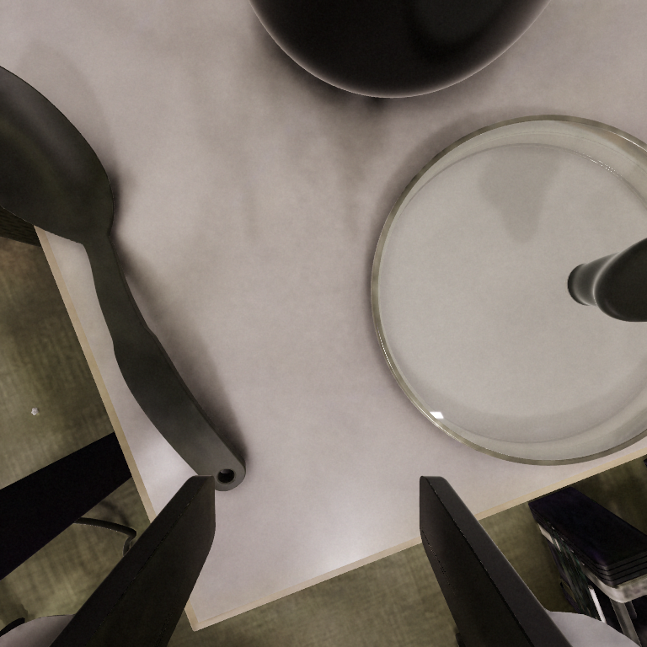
How far is the surface at column 363, row 129 from where the picture was taken in mm?
Answer:
149 millimeters
Can you tell how far the surface at column 354, row 133 is from the camera in mm?
Answer:
149 millimeters
From where this photo was taken, how far away is the black spoon at column 77, row 191 in mm?
Answer:
145 millimeters
Tell me the distance between the surface at column 131, row 457 and the black spoon at column 77, row 191. I need it in mm.
Answer:
200 millimeters
Tell me how far into the scene the surface at column 386, row 419 sits, measured from the camera. I need it in mm.
Answer:
149 millimeters
Let me know the depth of the surface at column 152, row 308. I need it in mm.
Answer:
149 millimeters
How far is it from the surface at column 363, row 129 over to the surface at column 152, row 308 in mm?
Answer:
207 millimeters
Is the surface at column 176, row 294 more distant from the camera than 260 millimeters?
Answer:
no
